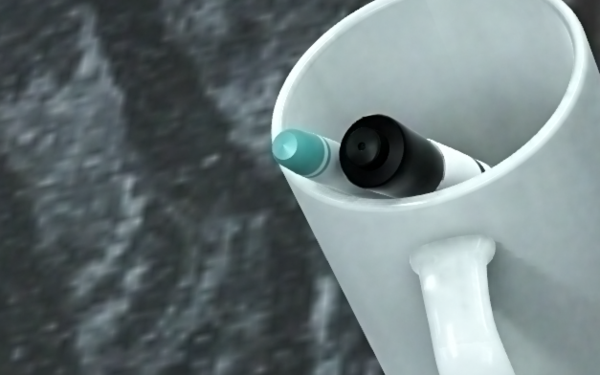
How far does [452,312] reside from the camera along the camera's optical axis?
69.3 centimetres

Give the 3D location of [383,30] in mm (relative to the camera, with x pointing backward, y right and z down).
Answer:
(-763, 21, -40)

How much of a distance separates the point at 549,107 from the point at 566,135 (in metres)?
0.067

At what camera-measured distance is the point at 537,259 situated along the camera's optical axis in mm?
719

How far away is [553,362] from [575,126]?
0.215 ft

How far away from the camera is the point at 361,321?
2.492ft

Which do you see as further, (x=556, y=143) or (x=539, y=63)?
(x=539, y=63)

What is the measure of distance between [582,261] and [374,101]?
3.08 inches

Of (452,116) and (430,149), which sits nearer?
(430,149)

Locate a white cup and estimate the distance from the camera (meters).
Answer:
(488,310), 0.693 meters

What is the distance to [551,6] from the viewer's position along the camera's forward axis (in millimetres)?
736

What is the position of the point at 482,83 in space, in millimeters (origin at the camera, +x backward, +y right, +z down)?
(-777, 48, -27)

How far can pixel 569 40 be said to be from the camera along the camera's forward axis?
73.3cm

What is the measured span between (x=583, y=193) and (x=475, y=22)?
65 mm

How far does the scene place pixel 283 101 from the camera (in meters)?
0.744

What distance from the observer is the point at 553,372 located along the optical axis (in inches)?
29.28

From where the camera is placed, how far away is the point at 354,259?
0.728 metres

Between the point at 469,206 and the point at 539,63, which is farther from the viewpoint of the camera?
the point at 539,63
